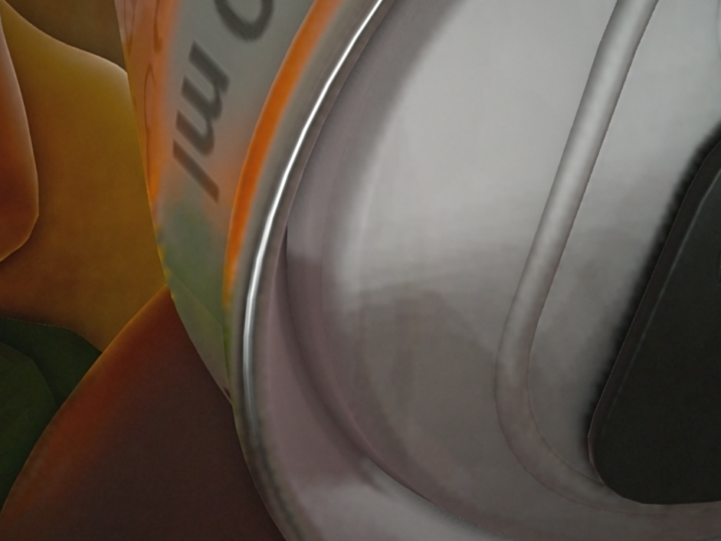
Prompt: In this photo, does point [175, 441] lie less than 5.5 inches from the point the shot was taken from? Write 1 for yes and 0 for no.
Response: 1

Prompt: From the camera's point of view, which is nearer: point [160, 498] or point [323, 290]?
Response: point [323, 290]

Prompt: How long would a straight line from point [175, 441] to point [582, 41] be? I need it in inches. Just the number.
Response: 2.0

